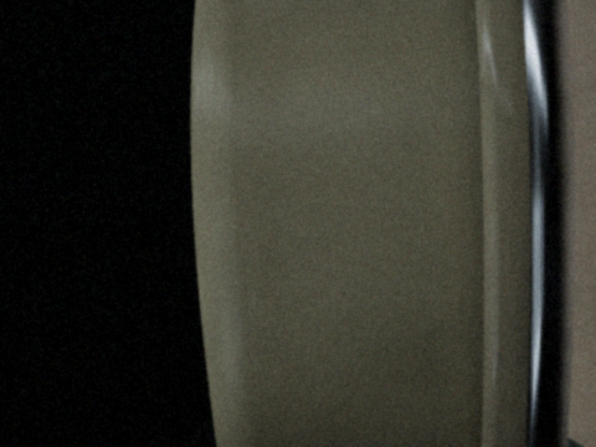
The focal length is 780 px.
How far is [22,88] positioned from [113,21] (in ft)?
0.640

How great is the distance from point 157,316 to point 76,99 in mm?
422

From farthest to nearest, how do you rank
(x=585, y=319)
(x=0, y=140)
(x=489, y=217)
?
(x=0, y=140) → (x=585, y=319) → (x=489, y=217)

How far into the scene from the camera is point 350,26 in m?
0.060

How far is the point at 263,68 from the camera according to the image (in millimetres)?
62

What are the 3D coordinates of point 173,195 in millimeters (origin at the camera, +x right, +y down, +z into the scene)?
(-233, -52, 1468)

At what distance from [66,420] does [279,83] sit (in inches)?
59.90

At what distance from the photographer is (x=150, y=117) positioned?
4.734ft

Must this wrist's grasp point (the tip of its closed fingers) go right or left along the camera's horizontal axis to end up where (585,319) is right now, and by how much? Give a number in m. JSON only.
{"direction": "right", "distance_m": 0.135}

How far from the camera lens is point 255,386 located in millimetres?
66

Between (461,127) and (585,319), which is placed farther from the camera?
(585,319)

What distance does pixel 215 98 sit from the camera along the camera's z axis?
0.208 ft

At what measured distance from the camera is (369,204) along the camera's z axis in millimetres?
59

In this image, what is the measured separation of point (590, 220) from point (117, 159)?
3.831 feet

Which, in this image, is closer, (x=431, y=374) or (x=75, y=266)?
(x=431, y=374)

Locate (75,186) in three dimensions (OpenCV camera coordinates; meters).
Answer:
(-0.402, -0.066, 1.428)

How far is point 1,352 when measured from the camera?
140.1 cm

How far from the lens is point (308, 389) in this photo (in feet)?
0.210

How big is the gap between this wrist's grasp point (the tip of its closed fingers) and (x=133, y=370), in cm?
142.9

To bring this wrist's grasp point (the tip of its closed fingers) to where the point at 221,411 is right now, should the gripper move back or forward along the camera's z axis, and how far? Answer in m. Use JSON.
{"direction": "back", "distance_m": 0.032}

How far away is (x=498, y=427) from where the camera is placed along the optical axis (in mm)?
56

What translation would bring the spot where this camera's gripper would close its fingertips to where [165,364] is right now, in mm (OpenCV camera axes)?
(-259, 240, 1388)

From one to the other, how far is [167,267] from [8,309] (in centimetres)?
28.6

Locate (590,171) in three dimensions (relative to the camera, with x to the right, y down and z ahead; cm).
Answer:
(14.6, -2.6, 38.3)

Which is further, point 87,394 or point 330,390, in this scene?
point 87,394

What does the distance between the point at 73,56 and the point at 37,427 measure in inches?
26.78

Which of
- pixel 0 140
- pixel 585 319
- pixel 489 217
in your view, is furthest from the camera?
pixel 0 140
